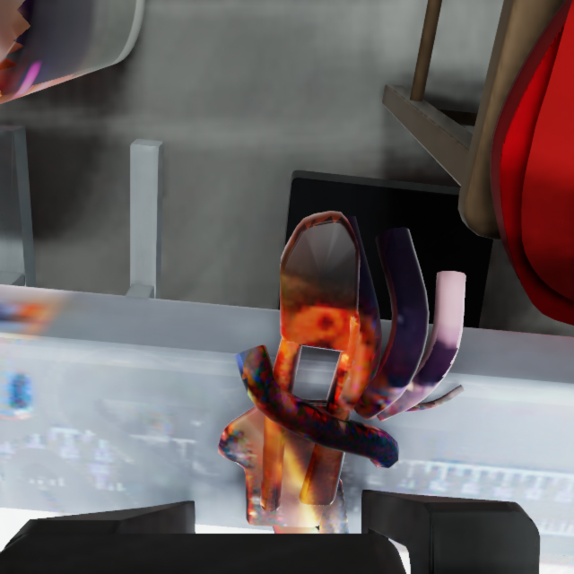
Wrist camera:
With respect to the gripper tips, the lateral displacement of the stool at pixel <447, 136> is 13.7 cm right.
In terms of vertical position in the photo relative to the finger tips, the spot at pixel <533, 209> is further up.
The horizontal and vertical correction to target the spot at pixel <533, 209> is 14.2 cm right and 10.1 cm up.
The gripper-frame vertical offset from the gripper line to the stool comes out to 16.9 cm up.
